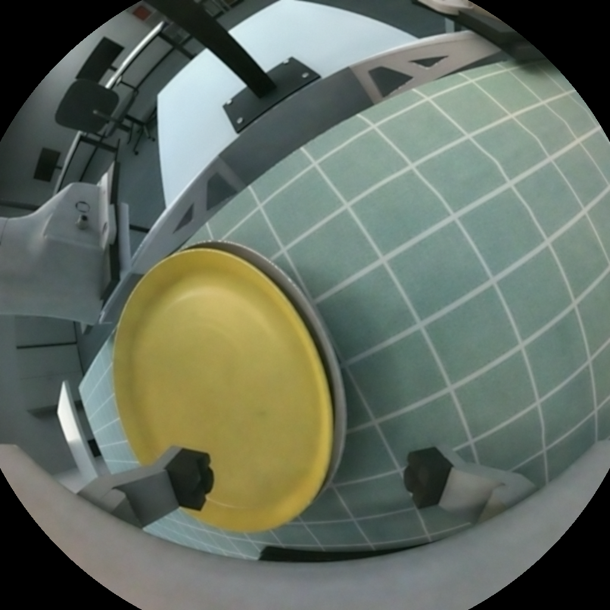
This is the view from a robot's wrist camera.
<question>Estimate depth: the yellow plate near (261, 416).</question>
<answer>0.123 m</answer>
<question>Is the spot at (86, 251) nearer the camera than the spot at (552, 271), or is it the reverse?</question>
<answer>The spot at (552, 271)</answer>
<question>Let me know the depth of the spot at (311, 382).</question>
<answer>0.114 m</answer>
<question>how far the spot at (552, 271) from the yellow plate near (261, 416)</question>
<answer>0.188 m</answer>
<question>What's the camera depth reading for the spot at (439, 355)?</question>
<answer>0.112 m</answer>
<question>how far away is the spot at (373, 239) from the camera in this shot</question>
<answer>0.127 m</answer>
<question>In this picture, how far from the camera is the spot at (509, 268)?</question>
<answer>0.094 m</answer>
